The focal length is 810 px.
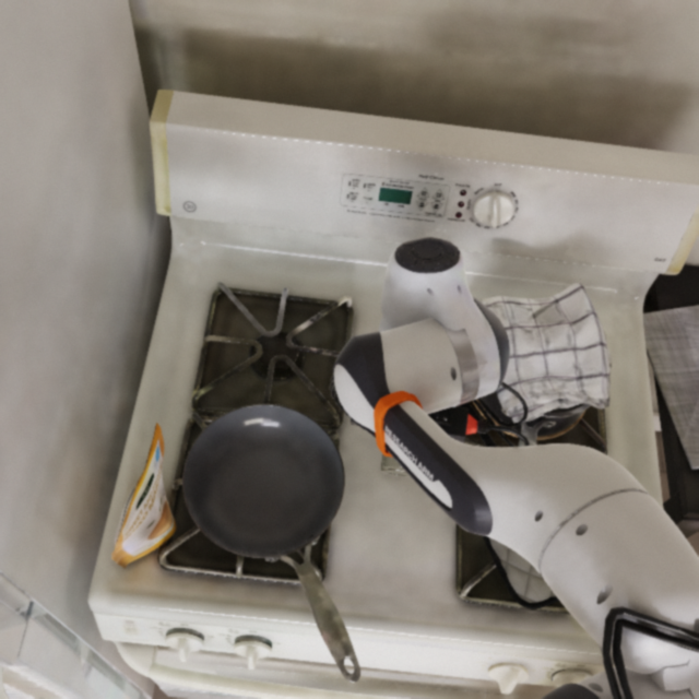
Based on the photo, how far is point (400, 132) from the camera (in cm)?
107.5

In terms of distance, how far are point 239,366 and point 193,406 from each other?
0.086 metres

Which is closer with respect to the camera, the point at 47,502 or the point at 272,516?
the point at 47,502

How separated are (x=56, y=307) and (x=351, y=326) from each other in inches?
19.25

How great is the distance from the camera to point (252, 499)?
3.475 feet

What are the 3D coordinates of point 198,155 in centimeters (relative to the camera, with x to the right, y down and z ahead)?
(-20.2, -25.9, 108.0)

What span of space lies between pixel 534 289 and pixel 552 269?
0.046 m

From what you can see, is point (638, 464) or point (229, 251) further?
point (229, 251)

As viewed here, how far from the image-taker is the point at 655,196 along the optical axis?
1.089 metres

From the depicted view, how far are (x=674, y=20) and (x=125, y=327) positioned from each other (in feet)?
2.879

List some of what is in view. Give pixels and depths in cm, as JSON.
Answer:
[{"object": "grate", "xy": [209, 387], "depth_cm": 113.5}, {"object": "oven knob", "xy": [499, 211], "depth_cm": 110.1}, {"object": "frying pan", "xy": [268, 499], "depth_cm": 106.1}]

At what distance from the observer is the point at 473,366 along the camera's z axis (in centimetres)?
80.7

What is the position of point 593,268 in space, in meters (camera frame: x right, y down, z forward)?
(0.381, -0.127, 1.262)

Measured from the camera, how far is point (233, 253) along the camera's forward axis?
1.282 m

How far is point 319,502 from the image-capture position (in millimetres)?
1060

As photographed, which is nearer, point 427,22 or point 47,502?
point 47,502

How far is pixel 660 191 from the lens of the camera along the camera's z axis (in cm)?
108.4

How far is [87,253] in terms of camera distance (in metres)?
0.953
